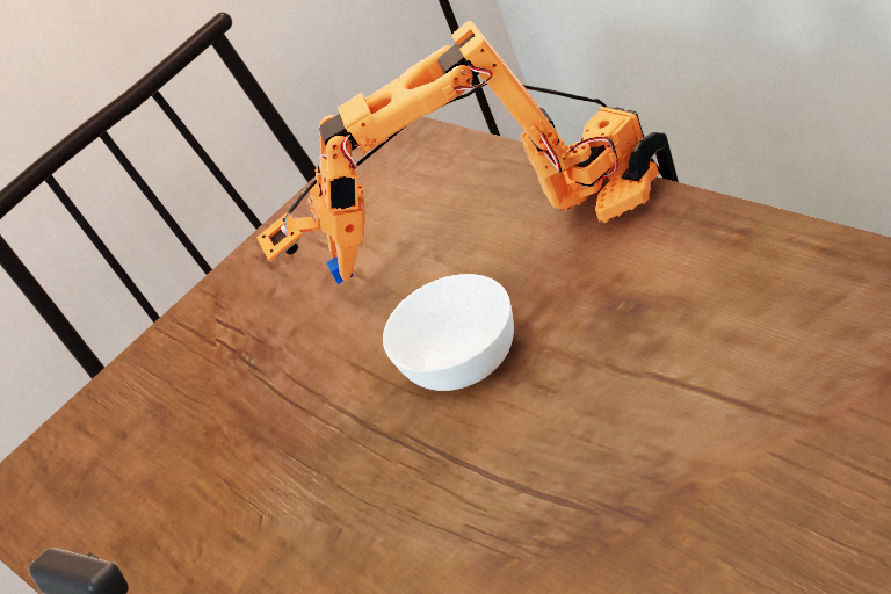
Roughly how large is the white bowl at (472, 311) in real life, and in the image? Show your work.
Physical size ~ 13.2 cm
Edge pixels: (393, 362), (510, 304)
Size in the image = sqrt((510 - 393)**2 + (362 - 304)**2) = 131 px
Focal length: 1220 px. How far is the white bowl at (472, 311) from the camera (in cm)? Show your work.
Distance from the camera = focal length * physical size / size in the image = 1220 * 13.2 / 131 = 122.9 cm
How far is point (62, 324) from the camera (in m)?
1.54
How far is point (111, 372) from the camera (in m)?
1.43
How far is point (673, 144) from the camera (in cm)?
216.8
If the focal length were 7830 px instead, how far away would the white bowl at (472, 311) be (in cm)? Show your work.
Distance from the camera = focal length * physical size / size in the image = 7830 * 13.2 / 131 = 789.0 cm
